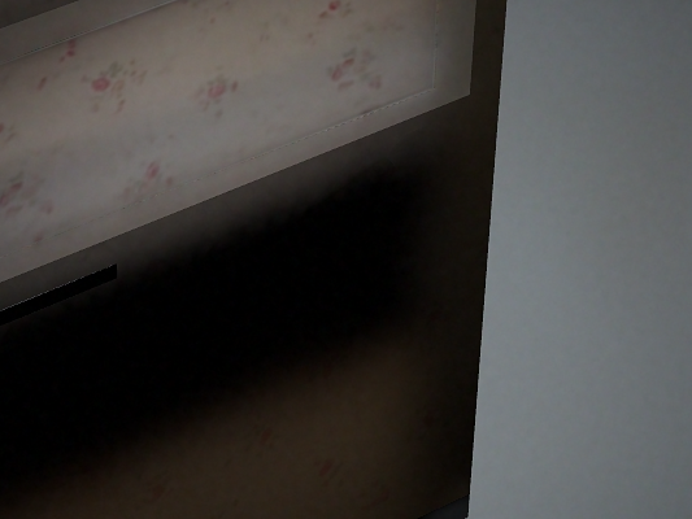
**Question:** How far apart are the spot at pixel (95, 386) and the spot at pixel (356, 367) in real space, point to point (centimeters)?
**Answer:** approx 48 cm

**Question:** What distance separates the spot at pixel (126, 305) from the camera (centimeters)?
**Answer:** Somewhere near 445 cm.

**Question:** Measure the spot at pixel (29, 9) to the spot at pixel (349, 197), straight line. (Unit: centimeters)
**Answer:** Estimated: 71 cm.

